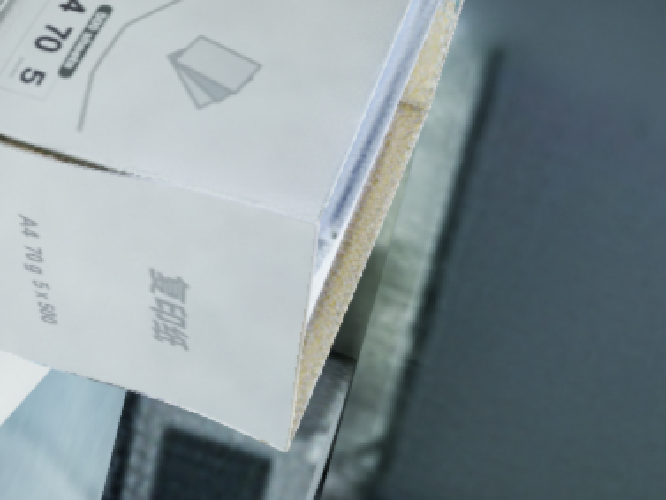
i need the depth for the white copy paper box at x=108, y=117
about 72 cm

The surface at x=216, y=235 is how far from the camera?
about 73 cm

For the log: distance between the surface at x=216, y=235 and the white copy paper box at x=108, y=117?
about 9 cm

Which lies at a shorter distance from the camera: the surface at x=444, y=41 or the surface at x=131, y=34?
the surface at x=131, y=34

What distance separates the surface at x=447, y=34 from the camera?
about 99 cm

